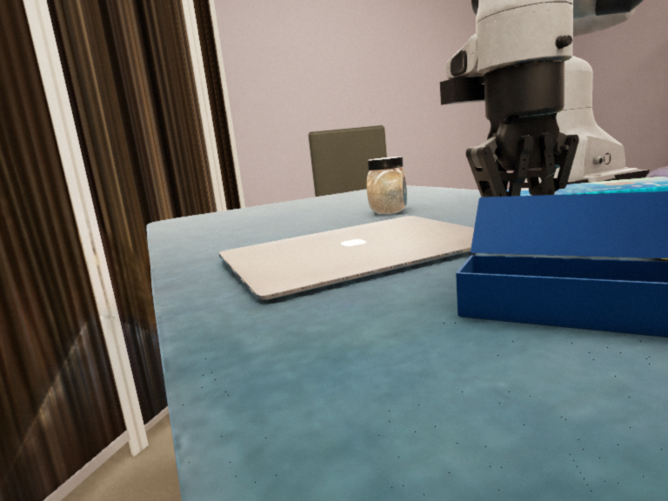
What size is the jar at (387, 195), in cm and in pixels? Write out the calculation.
Actual size ≈ 8.0 cm
Endpoints: (384, 169), (389, 213)
Size in pixels = √((389 - 384)² + (213 - 169)²) = 44 px
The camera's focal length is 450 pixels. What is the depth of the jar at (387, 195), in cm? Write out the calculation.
Depth = focal length · actual size / size in pixels = 450 · 8.0 / 44 = 81.8 cm
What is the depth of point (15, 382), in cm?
104.6
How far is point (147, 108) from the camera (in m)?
1.424
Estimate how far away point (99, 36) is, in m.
1.275
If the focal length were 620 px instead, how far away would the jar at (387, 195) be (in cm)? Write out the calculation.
Depth = focal length · actual size / size in pixels = 620 · 8.0 / 44 = 112.7 cm
